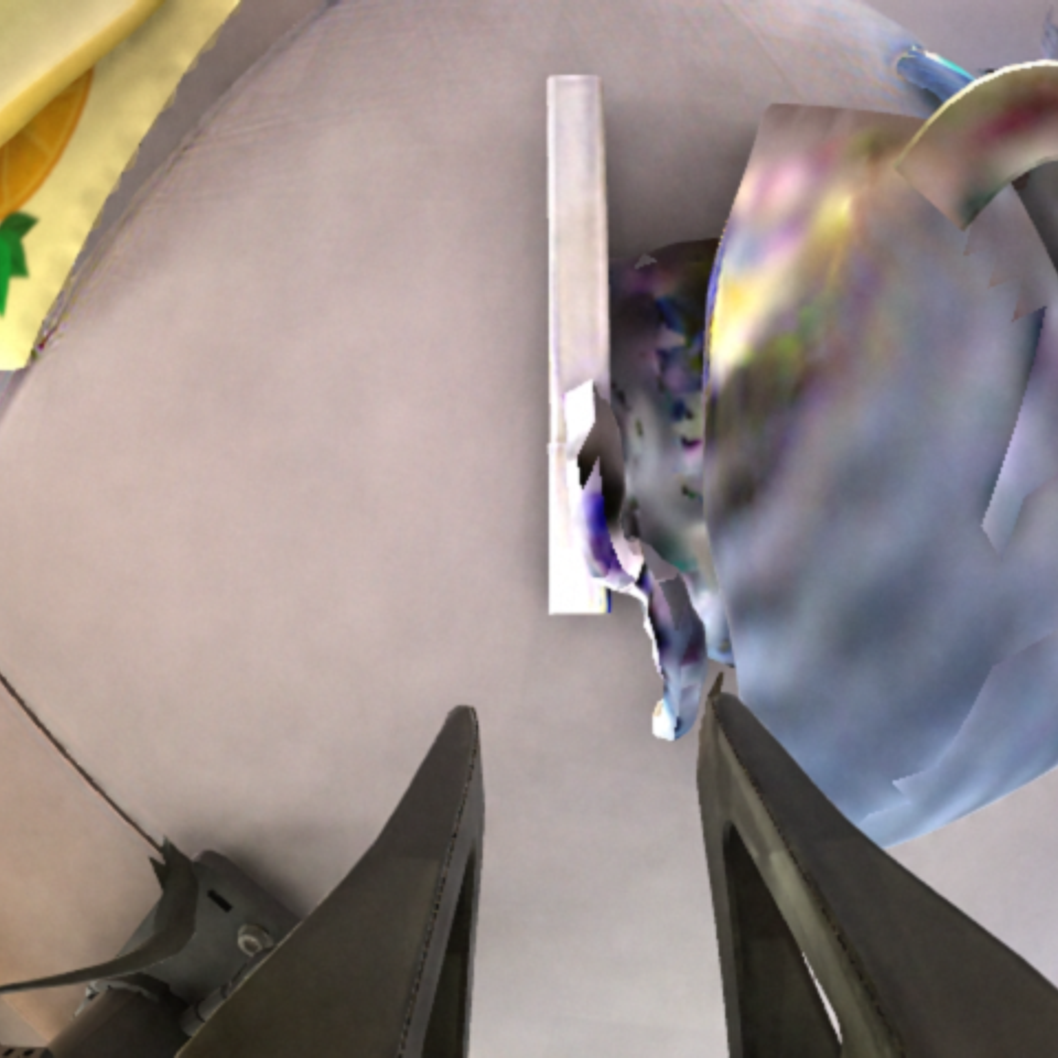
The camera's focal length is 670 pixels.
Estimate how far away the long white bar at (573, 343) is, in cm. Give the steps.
Actual size ~ 1.6 cm
Edge pixels: (549, 343), (608, 343)
Apparent size = 608 - 549 = 59 px
Depth = focal length * actual size / apparent size = 670 * 1.6 / 59 = 18.2 cm
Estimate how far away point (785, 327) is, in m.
0.13
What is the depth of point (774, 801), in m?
0.07
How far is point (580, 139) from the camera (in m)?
0.17
